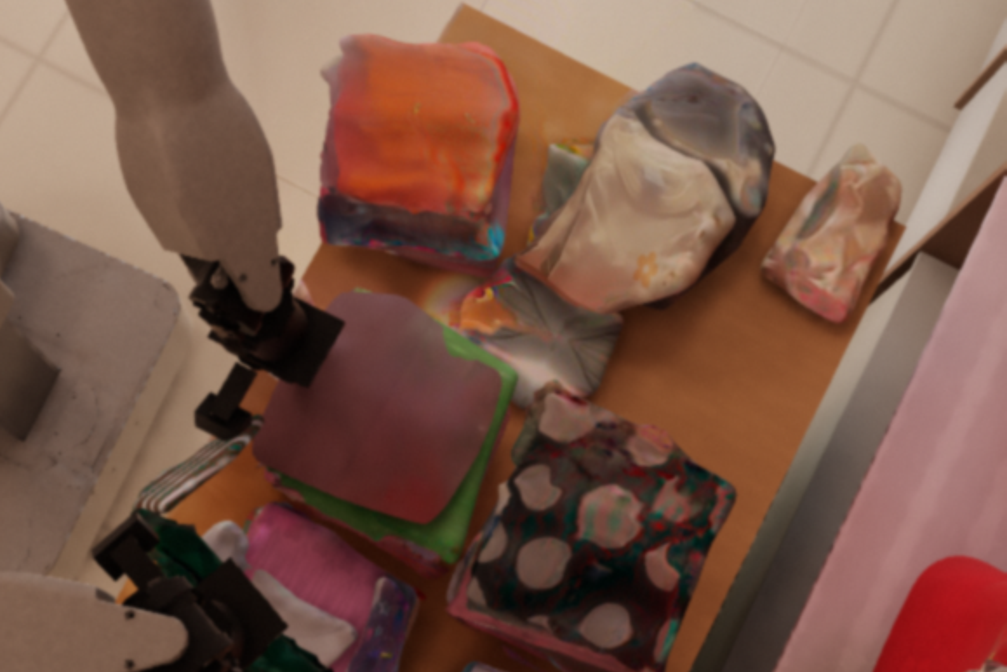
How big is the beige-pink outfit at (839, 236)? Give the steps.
Physical size ≈ 18.7 cm
Endpoints: (798, 301), (885, 167)
Size in pixels = √((885 - 798)² + (301 - 167)²) = 160 px
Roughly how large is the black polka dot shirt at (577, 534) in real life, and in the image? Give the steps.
Physical size ≈ 19.4 cm
Endpoints: (497, 503), (697, 581)
Size in pixels = √((697 - 497)² + (581 - 503)²) = 215 px
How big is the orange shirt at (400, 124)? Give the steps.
Physical size ≈ 18.7 cm
Endpoints: (333, 116), (509, 137)
Size in pixels = √((509 - 333)² + (137 - 116)²) = 177 px
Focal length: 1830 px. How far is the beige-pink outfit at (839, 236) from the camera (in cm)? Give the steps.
Depth = focal length · physical size / size in pixels = 1830 · 18.7 / 160 = 213.9 cm
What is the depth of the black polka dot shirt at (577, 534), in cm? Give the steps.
Depth = focal length · physical size / size in pixels = 1830 · 19.4 / 215 = 165.1 cm
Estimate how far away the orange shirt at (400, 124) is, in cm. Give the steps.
Depth = focal length · physical size / size in pixels = 1830 · 18.7 / 177 = 193.3 cm
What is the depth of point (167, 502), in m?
1.487
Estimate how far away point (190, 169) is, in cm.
137.8
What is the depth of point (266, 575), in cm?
173.6
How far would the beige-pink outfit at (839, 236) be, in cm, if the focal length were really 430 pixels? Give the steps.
Depth = focal length · physical size / size in pixels = 430 · 18.7 / 160 = 50.3 cm
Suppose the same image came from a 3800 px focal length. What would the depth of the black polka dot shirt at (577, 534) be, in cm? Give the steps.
Depth = focal length · physical size / size in pixels = 3800 · 19.4 / 215 = 342.9 cm
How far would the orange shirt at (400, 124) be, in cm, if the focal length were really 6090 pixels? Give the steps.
Depth = focal length · physical size / size in pixels = 6090 · 18.7 / 177 = 643.4 cm
